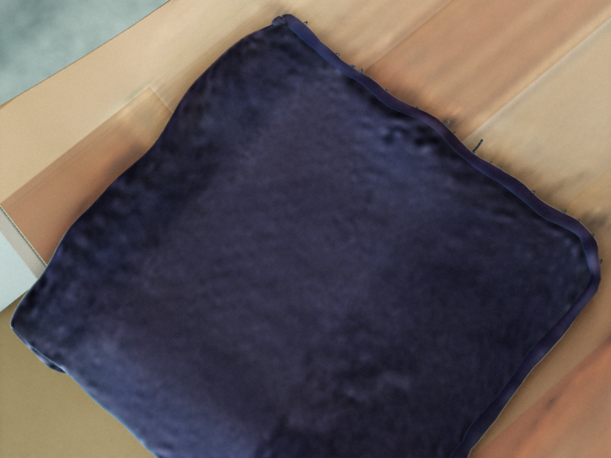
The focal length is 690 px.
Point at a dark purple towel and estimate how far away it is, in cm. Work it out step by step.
Location: (205, 293)
Edge pixels: (143, 154), (484, 434)
Size in pixels = sqrt((484 - 143)^2 + (434 - 154)^2) = 441 px
Real size: about 10.4 cm
Depth = focal length * real size / size in pixels = 690 * 10.4 / 441 = 16.3 cm
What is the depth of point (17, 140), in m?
0.178
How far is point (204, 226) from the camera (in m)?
0.167
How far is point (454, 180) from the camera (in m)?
0.166
